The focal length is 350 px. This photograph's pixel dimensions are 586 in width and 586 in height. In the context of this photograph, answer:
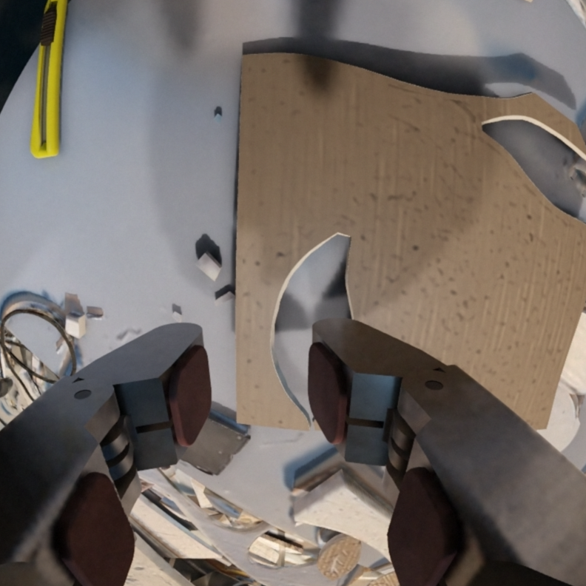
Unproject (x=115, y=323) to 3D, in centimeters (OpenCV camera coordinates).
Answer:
(-12.1, 2.0, 21.6)

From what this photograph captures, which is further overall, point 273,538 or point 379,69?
point 273,538

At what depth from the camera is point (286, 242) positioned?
17.7 cm

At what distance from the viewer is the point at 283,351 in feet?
0.73

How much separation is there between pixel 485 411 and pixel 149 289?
0.642 ft

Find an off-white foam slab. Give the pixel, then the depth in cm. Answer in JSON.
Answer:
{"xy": [152, 581], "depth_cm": 33.4}

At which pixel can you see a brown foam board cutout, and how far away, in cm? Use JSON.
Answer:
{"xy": [485, 230], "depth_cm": 16.8}

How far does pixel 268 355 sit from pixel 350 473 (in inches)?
6.10

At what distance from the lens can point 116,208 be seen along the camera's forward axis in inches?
7.36

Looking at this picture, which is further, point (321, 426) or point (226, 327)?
point (226, 327)

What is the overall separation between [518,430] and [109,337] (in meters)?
0.24

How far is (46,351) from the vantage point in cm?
22.5

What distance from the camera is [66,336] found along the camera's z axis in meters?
0.21

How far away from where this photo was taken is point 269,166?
0.549 ft

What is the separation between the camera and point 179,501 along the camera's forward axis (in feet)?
0.88

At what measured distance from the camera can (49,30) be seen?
12.9cm

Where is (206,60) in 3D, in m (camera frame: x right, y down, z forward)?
(-0.044, -0.129, 0.157)

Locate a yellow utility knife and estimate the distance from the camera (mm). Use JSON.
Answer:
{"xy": [56, 12], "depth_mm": 127}

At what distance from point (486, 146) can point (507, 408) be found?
14.8cm

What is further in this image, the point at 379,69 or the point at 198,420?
the point at 379,69
